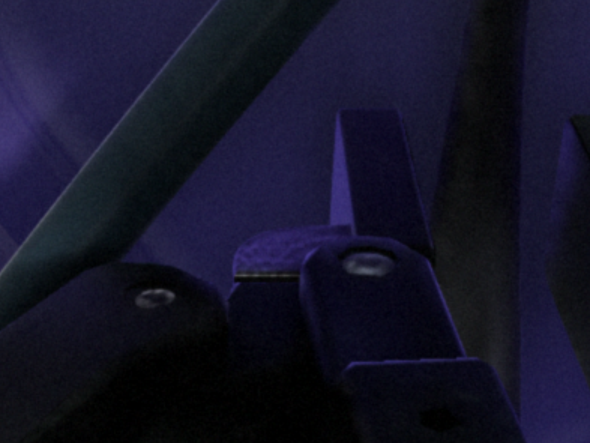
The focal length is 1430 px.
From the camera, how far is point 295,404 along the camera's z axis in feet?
0.40

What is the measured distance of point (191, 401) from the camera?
117 mm

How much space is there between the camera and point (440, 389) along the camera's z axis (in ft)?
0.33

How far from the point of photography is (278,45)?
4.99 inches

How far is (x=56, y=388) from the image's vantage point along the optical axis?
4.14 inches

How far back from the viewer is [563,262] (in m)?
0.17

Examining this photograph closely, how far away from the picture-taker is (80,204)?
12.9cm

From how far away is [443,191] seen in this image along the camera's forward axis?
175 mm

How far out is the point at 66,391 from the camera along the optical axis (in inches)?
4.12
